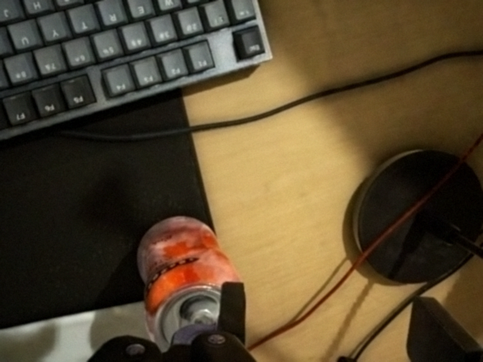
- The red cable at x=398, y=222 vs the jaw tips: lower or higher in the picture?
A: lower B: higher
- B
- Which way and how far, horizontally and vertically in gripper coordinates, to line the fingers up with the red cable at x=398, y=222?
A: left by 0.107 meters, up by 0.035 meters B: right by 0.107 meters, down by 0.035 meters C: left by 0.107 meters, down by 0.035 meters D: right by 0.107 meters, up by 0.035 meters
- B
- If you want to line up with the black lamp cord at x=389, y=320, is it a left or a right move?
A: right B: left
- A
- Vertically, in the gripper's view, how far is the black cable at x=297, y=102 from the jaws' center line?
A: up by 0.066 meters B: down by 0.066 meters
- A
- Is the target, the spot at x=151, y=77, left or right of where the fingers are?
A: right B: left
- B
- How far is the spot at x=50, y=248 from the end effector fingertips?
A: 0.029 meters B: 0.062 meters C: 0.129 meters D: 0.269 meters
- D
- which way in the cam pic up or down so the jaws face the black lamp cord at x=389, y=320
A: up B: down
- B
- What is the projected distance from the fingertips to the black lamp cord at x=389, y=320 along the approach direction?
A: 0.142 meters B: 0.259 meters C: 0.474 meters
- B
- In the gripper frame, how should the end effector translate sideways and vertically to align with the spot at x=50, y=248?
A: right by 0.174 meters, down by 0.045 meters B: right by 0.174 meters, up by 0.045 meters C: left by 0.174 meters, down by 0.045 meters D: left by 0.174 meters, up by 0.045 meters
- C
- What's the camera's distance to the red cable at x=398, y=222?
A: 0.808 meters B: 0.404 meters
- B
